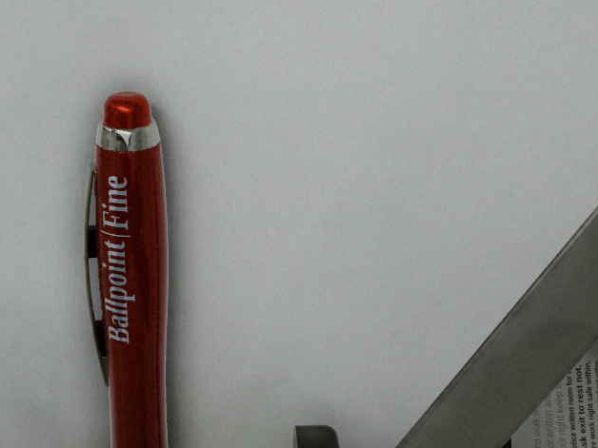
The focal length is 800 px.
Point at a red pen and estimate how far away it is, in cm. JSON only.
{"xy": [140, 357], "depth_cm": 14.5}
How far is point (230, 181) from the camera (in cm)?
14.6
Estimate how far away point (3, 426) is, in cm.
16.7
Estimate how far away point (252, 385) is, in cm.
16.3
